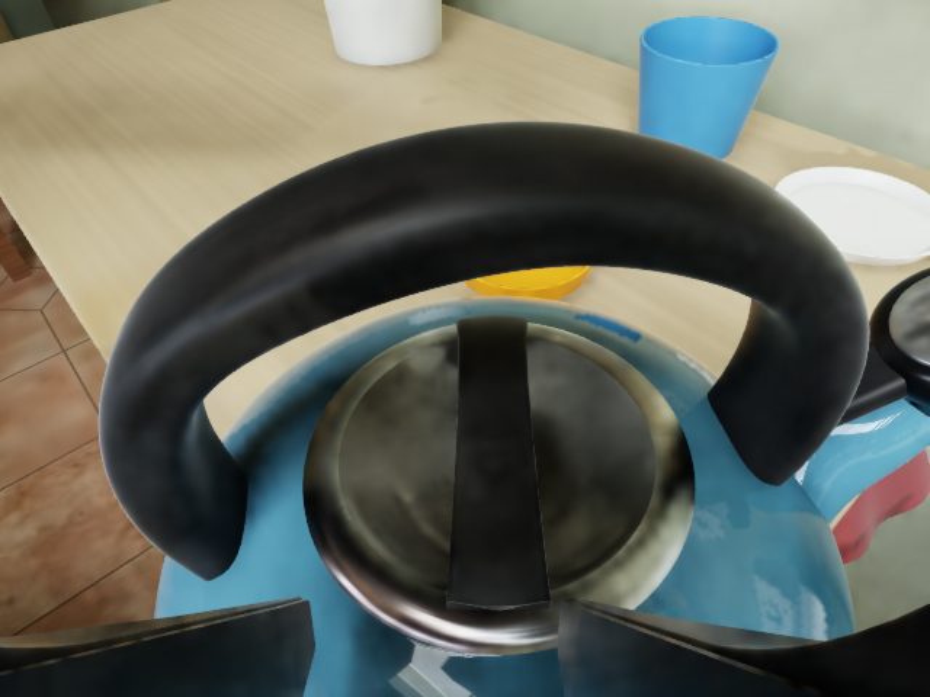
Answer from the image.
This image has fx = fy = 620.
what's the forward distance to the blue kettle at pixel [759, 498] from the fingertips along the approach axis
Give it in cm. Just the number. 4.4
What left-right shift would put the TCP in line with the blue kettle at pixel [759, 498]? Give it in cm. Just the number. Positive means right. 7.6
Pixel [583, 286]: how far in front of the fingers, along the direction the hand points? Give it in cm. Just the number. 26.7
does pixel [859, 522] fall within 16 cm of gripper tips No
Which way should the end effector shift to line up with pixel [583, 286], left or right? right
